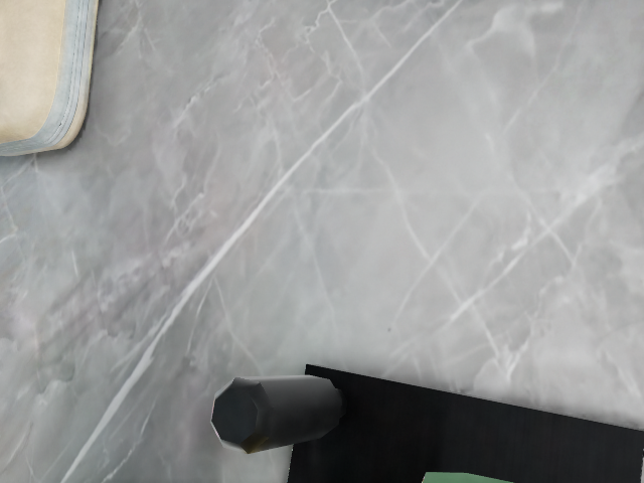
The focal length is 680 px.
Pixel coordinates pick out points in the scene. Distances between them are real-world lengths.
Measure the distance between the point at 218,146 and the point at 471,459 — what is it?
174 millimetres

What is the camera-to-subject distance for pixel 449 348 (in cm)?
25.3

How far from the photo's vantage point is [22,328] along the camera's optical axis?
1.141 ft

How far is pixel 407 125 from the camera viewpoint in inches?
10.84

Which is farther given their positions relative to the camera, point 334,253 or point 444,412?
point 334,253

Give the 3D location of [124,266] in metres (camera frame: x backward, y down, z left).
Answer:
(-0.326, 0.012, 0.095)

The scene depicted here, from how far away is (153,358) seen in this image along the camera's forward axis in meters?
0.310

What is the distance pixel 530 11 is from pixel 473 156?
2.36 inches

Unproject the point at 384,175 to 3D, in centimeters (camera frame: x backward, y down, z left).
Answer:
(-27.6, -2.7, -2.6)

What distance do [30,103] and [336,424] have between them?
0.204 m

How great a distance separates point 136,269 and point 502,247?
0.171 metres

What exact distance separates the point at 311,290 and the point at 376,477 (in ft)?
0.256

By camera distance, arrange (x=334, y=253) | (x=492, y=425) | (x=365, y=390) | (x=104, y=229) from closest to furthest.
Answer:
(x=492, y=425)
(x=365, y=390)
(x=334, y=253)
(x=104, y=229)

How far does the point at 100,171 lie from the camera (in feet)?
1.125

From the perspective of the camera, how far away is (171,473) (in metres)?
0.296

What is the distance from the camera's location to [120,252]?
0.329 m

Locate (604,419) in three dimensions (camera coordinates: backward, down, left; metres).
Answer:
(-0.227, 0.060, -0.095)

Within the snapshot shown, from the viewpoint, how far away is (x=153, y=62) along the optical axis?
1.115 feet

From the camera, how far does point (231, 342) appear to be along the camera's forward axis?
0.294m

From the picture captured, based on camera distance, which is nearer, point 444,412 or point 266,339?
point 444,412

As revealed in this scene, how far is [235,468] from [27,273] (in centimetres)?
15.7

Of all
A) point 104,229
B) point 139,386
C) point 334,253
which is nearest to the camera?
point 334,253
